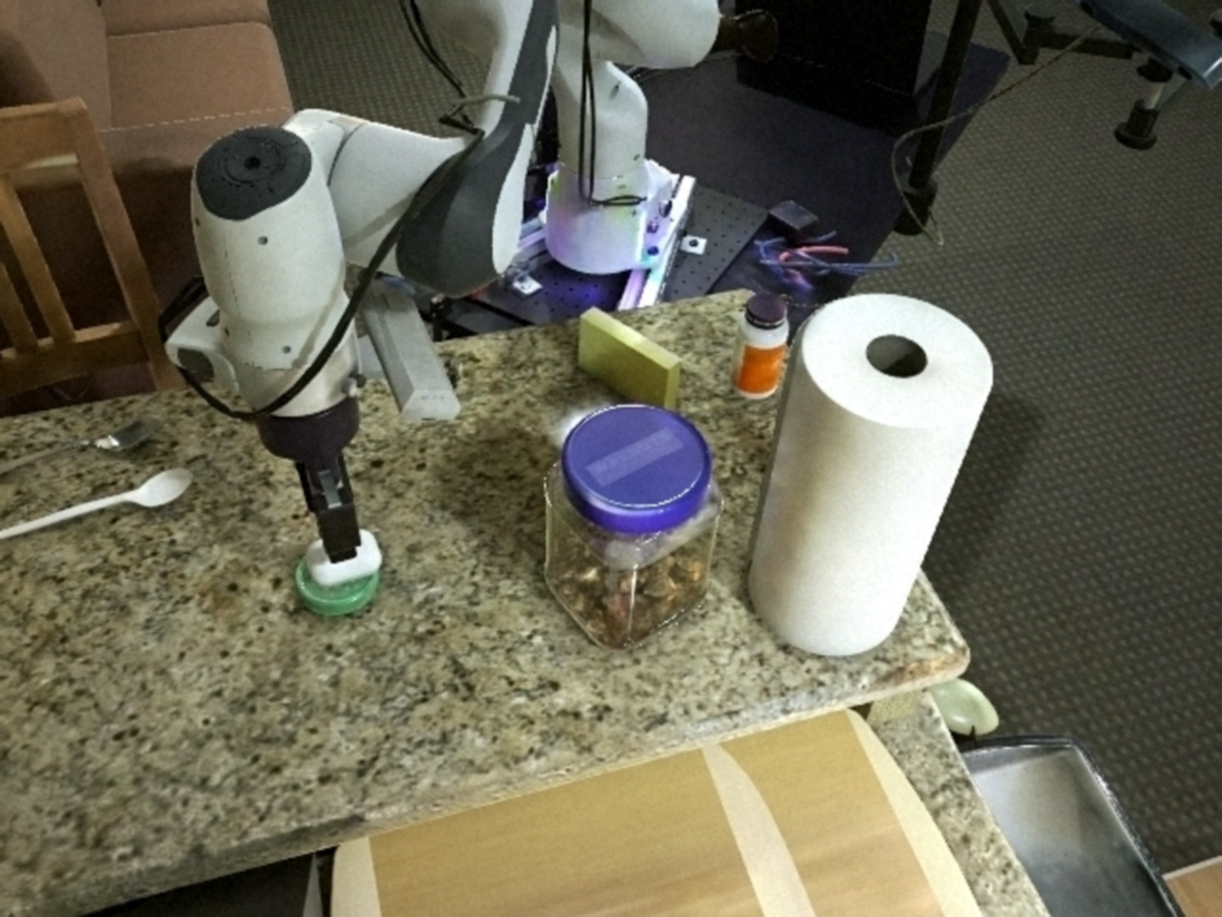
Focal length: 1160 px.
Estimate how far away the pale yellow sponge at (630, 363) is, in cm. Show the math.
Physical size: about 11.8 cm
Edges: (578, 332), (677, 392)
Size in the image = sqrt((677 - 578)^2 + (392 - 332)^2) = 116 px
Depth = focal length * physical size / size in the image = 1160 * 11.8 / 116 = 118.0 cm
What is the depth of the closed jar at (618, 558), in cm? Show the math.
Physical size: about 13.6 cm
Edges: (546, 551), (710, 568)
Size in the image = sqrt((710 - 546)^2 + (568 - 551)^2) = 165 px
Depth = focal length * physical size / size in the image = 1160 * 13.6 / 165 = 95.6 cm
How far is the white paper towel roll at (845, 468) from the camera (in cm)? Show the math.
Physical size: about 14.3 cm
Edges: (771, 439), (943, 507)
Size in the image = sqrt((943 - 771)^2 + (507 - 439)^2) = 185 px
Depth = focal length * physical size / size in the image = 1160 * 14.3 / 185 = 89.7 cm
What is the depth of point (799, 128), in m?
1.923
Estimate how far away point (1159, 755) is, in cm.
201.4
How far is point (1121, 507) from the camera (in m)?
2.391
